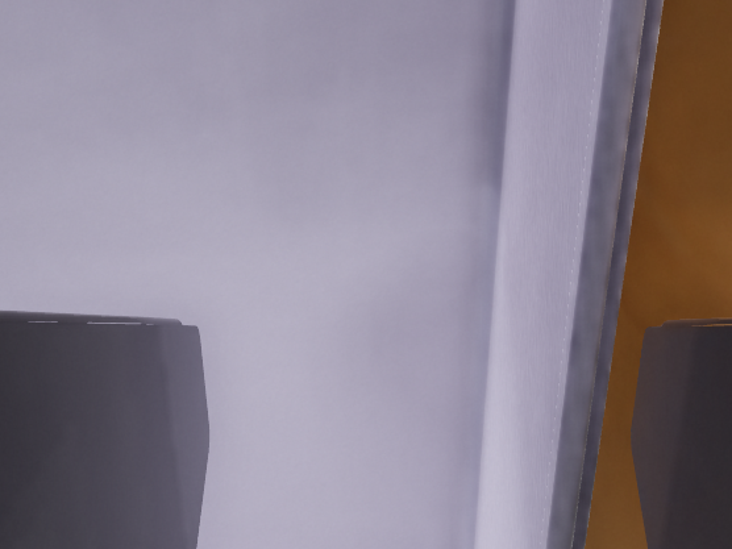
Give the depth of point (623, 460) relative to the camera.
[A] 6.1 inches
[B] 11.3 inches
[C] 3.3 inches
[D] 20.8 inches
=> [A] 6.1 inches
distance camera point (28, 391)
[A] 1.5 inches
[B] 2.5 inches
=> [B] 2.5 inches
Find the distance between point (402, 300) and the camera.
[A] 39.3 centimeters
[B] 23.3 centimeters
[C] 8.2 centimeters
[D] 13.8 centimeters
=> [D] 13.8 centimeters
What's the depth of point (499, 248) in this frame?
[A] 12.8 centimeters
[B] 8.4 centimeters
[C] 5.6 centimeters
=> [A] 12.8 centimeters
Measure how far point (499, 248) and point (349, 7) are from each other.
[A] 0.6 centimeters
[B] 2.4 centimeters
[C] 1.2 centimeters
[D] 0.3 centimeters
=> [B] 2.4 centimeters
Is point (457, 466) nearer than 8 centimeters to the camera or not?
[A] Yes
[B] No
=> [B] No
